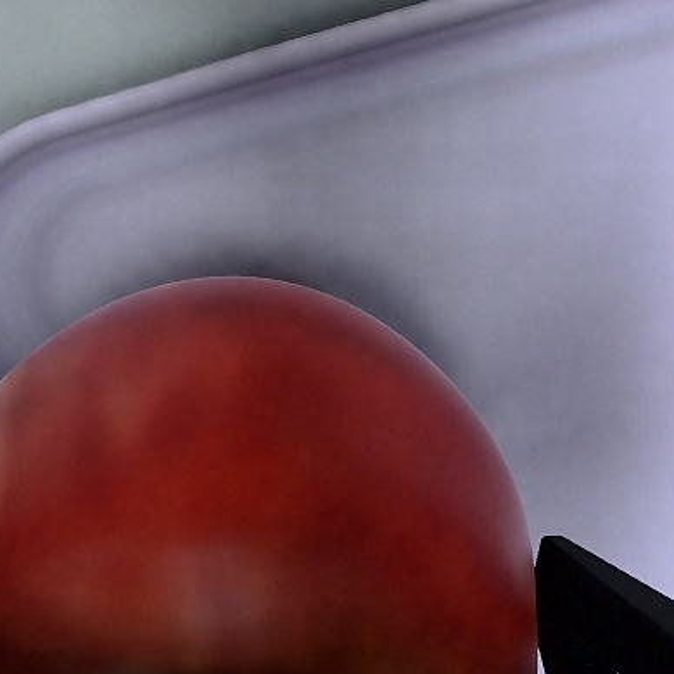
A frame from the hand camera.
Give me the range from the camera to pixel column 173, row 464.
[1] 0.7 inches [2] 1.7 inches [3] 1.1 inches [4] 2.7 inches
4
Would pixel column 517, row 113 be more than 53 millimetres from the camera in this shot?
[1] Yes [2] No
1
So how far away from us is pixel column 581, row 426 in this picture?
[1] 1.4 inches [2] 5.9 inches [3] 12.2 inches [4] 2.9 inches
2
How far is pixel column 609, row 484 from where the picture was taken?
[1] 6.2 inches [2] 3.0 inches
1
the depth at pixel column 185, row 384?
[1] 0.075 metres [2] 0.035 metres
1
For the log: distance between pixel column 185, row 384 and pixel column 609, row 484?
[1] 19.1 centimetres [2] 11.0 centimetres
2
